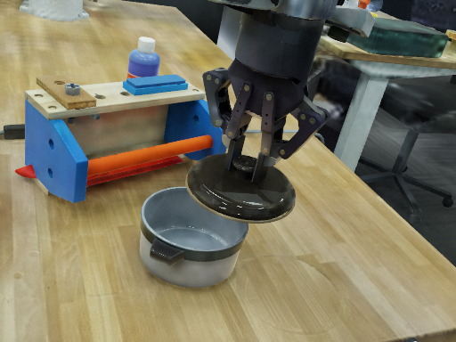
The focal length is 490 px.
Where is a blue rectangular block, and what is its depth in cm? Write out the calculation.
Location: (150, 88)
Endpoints: (123, 88), (185, 81)
Size in pixels = sqrt((185 - 123)**2 + (88 - 81)**2) = 62 px
Actual size ~ 9.4 cm
Depth = focal length * actual size / size in pixels = 490 * 9.4 / 62 = 74.3 cm
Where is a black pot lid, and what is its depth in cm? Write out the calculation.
Location: (249, 207)
Endpoints: (187, 174), (295, 201)
Size in pixels = sqrt((295 - 187)**2 + (201 - 174)**2) = 111 px
Actual size ~ 12.1 cm
Depth = focal length * actual size / size in pixels = 490 * 12.1 / 111 = 53.4 cm
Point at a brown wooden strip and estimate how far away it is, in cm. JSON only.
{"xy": [46, 83], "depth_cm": 63.0}
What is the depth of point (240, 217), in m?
0.492
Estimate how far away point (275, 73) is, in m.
0.437
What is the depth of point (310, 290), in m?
0.582
